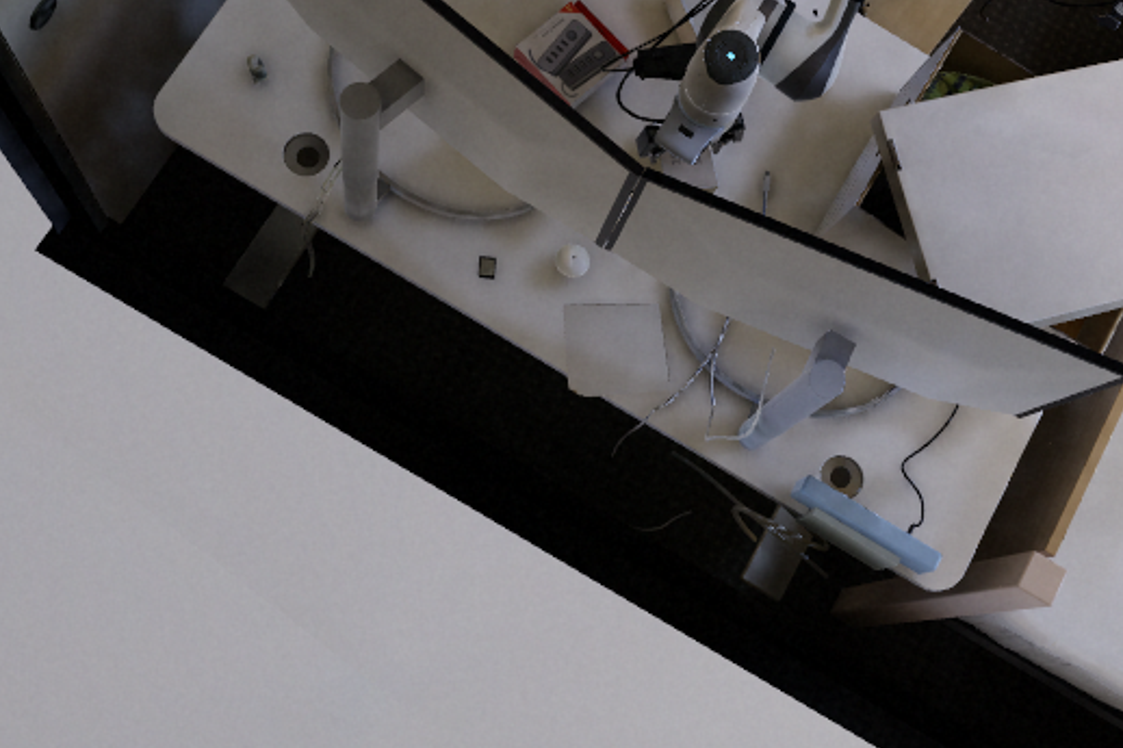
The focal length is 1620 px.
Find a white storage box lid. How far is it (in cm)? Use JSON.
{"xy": [983, 211], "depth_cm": 215.5}
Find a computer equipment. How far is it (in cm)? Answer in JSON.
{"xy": [402, 37], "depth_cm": 189.7}
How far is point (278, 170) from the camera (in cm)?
230.6
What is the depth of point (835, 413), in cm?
234.0
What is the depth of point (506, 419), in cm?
320.5
